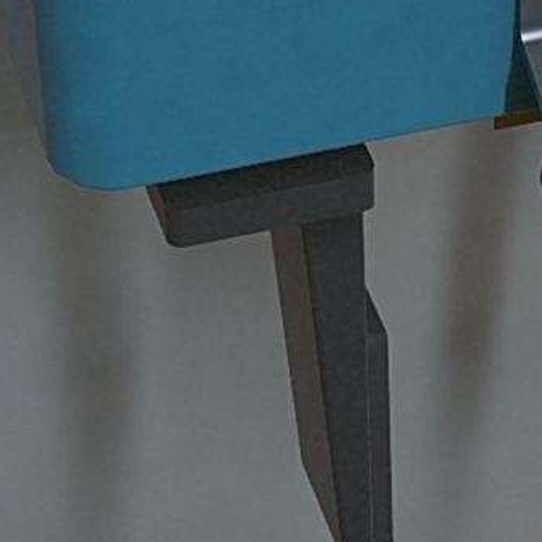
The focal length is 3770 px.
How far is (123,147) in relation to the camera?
0.455 metres

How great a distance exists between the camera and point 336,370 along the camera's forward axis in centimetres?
50.3

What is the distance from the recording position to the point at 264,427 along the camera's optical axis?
26.26 inches

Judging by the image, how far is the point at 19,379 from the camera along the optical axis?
2.105 feet

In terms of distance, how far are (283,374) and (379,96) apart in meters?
0.203

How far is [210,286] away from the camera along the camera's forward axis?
0.639 meters

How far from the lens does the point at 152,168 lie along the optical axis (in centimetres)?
45.8

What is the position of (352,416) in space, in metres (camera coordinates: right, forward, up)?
(0.011, 0.509, -0.020)

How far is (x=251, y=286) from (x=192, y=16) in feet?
0.653

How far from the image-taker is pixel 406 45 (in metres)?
0.457

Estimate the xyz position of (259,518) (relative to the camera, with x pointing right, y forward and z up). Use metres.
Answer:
(-0.002, 0.683, -0.045)

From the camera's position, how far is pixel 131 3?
0.442 m

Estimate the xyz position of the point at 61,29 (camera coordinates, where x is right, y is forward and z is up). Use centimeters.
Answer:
(-2.5, 44.5, 2.8)

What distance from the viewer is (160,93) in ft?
1.482
